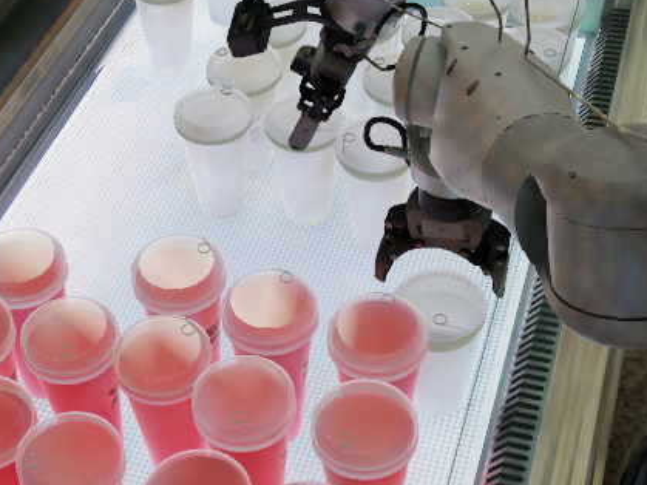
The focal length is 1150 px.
1. I need the actual distance from the pink cup located at (67, 447) to the white cup located at (209, 111), not the on-screen one.
[1] 0.107 m
[2] 0.231 m
[3] 1.083 m
[4] 0.500 m
4
2. Need depth of the white cup located at (209, 111) from the camera.
[1] 1.961 m
[2] 1.320 m
[3] 0.888 m
[4] 2.913 m
2
3. The surface at (527, 217) from the surface at (467, 116), distance?
[1] 0.187 m
[2] 0.125 m
2
4. The pink cup located at (67, 447) is how far from the camera?
[1] 1.579 m
[2] 0.564 m
[3] 0.944 m
[4] 2.642 m
3
